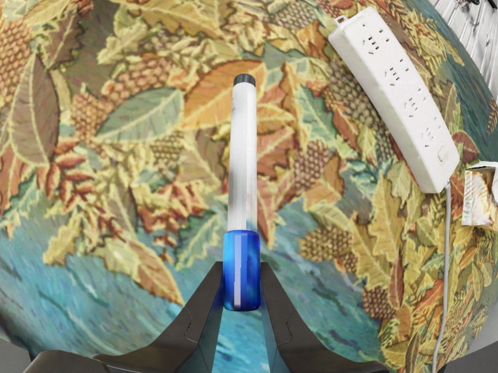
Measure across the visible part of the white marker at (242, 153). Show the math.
Physical size: about 1.4 cm
Opposite edges: (230, 153), (256, 153)
Apparent size = 256 - 230 = 26 px
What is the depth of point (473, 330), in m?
0.36
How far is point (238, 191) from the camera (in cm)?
13.0
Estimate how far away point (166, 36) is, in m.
0.23
